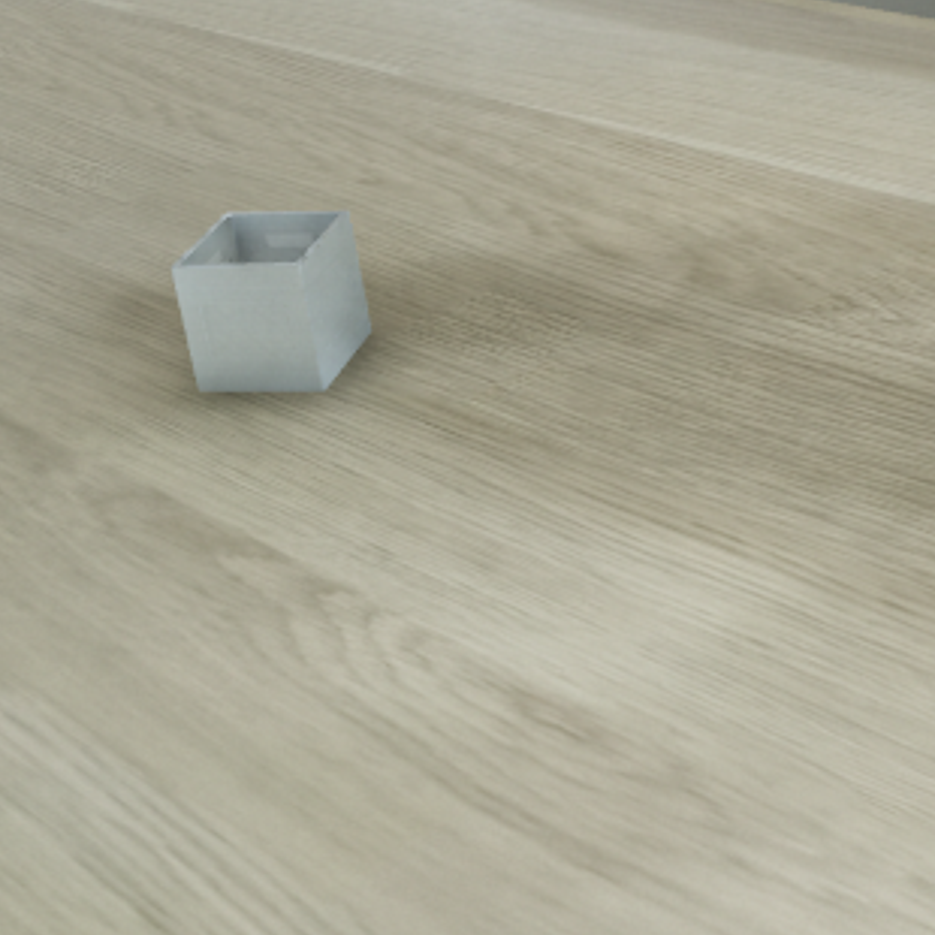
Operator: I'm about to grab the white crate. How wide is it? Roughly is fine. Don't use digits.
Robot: Five centimetres.
